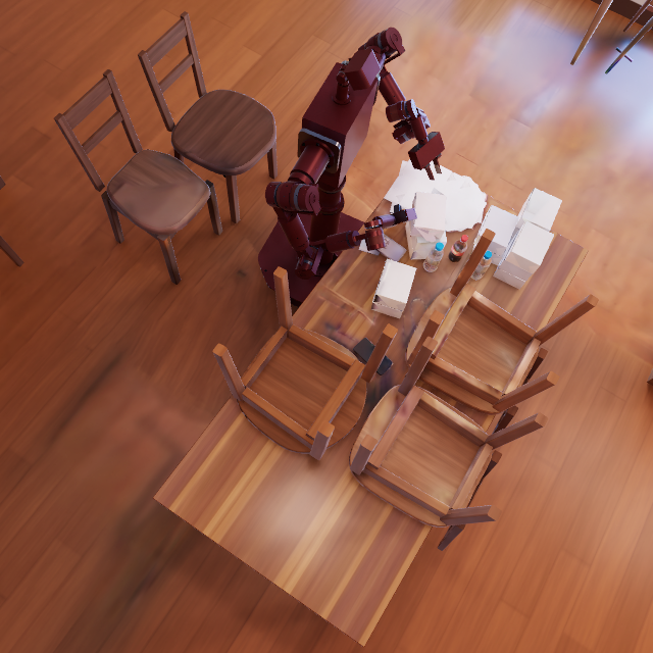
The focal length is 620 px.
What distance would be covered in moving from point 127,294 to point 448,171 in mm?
1728

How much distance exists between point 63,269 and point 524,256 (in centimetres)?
231.3

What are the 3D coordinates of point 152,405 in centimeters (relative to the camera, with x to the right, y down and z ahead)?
(-84.3, 38.3, 300.4)

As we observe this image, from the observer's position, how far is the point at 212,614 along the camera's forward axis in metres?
2.67

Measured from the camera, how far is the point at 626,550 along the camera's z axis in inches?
114.16

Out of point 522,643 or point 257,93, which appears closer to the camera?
point 522,643

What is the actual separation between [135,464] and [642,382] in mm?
2592

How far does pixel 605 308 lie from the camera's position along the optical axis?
3401 mm

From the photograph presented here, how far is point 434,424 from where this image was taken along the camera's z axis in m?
2.25

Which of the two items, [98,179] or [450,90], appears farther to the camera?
[450,90]

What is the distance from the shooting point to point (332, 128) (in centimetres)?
208.4

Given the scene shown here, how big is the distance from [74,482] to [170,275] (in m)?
1.10

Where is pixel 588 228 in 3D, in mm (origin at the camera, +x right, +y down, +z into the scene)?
(1521, -572, 3604)

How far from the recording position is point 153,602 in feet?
8.75

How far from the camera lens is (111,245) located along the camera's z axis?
10.927ft

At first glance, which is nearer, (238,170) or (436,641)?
(436,641)

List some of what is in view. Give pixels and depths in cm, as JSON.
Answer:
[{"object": "upturned seat", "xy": [304, 371], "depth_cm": 228.9}, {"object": "upturned chair", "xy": [396, 448], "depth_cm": 220.4}]

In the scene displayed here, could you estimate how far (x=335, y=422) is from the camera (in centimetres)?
222.2
